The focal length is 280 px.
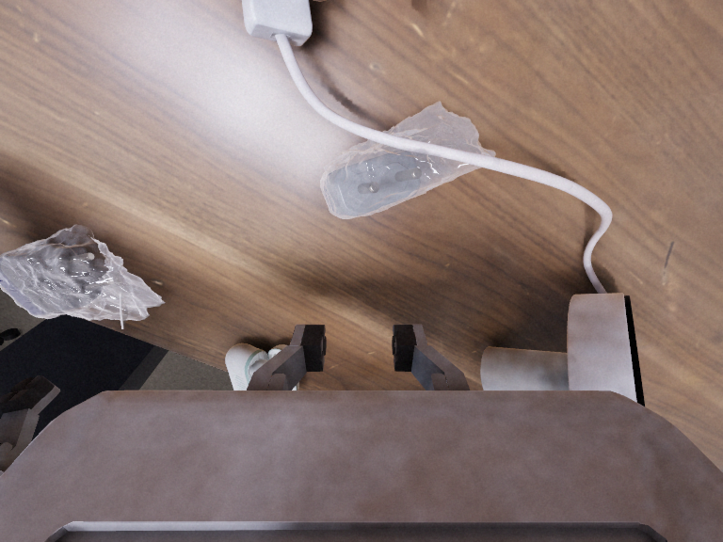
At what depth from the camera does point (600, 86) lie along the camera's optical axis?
14.8 cm

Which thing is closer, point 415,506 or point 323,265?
point 415,506

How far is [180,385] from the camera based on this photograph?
61.09 inches

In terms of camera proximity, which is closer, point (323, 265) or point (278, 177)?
point (278, 177)

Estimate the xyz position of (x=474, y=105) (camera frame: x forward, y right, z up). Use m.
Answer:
(0.152, 0.060, 0.088)

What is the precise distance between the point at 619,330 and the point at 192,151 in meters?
0.250

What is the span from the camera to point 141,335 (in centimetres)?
22.8

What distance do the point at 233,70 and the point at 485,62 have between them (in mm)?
125

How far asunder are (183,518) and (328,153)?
0.159 meters

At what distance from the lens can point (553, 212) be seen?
0.183 metres

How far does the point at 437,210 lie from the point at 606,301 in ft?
0.371

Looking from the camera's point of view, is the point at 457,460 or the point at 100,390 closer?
the point at 457,460

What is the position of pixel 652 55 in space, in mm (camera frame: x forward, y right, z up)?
(142, 146, 107)

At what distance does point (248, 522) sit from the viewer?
69mm

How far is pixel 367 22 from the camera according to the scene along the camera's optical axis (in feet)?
0.437

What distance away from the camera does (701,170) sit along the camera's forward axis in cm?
17.1

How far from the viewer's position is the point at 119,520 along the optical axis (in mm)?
69
